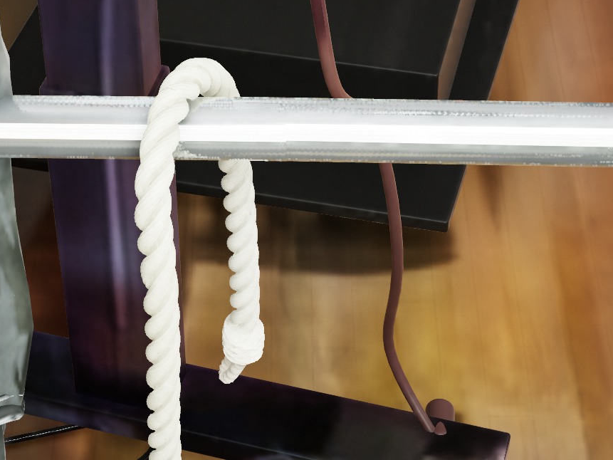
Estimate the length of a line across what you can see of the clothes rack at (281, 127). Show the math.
Actual span ≈ 2.1 cm
Edge pixels: (392, 162), (393, 99)
Span in the image = √((393 - 392)² + (162 - 99)²) = 63 px
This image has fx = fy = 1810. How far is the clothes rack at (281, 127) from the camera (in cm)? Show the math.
Depth = focal length × actual span / span in the image = 1810 × 2.1 / 63 = 60.3 cm
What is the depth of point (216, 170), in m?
1.68
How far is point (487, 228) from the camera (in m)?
1.79
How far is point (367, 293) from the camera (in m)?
1.74
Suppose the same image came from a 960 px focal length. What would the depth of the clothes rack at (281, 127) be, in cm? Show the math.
Depth = focal length × actual span / span in the image = 960 × 2.1 / 63 = 32.0 cm
